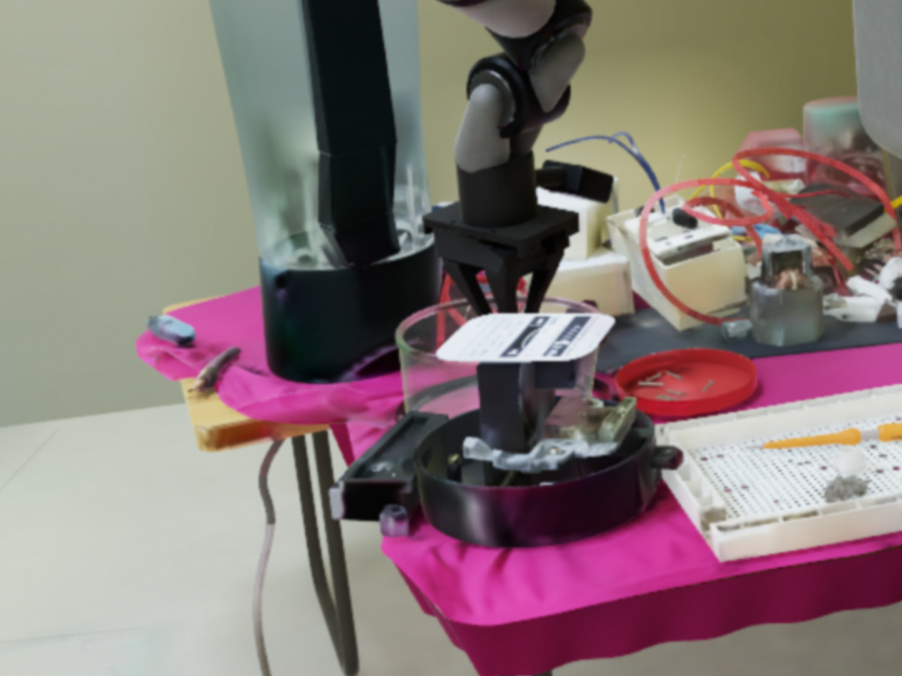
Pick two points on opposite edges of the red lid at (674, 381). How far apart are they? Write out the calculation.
True span ≈ 10.9 cm
Edges: (615, 381), (756, 381)
Span in pixels = 756 - 615 = 141 px
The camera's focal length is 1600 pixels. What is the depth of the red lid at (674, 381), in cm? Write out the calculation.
Distance from the camera = focal length * true span / span in pixels = 1600 * 10.9 / 141 = 123.7 cm
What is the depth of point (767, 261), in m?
1.26
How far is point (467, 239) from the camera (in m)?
1.15
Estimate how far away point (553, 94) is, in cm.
109.0
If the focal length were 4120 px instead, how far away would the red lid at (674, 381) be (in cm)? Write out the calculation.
Distance from the camera = focal length * true span / span in pixels = 4120 * 10.9 / 141 = 318.5 cm
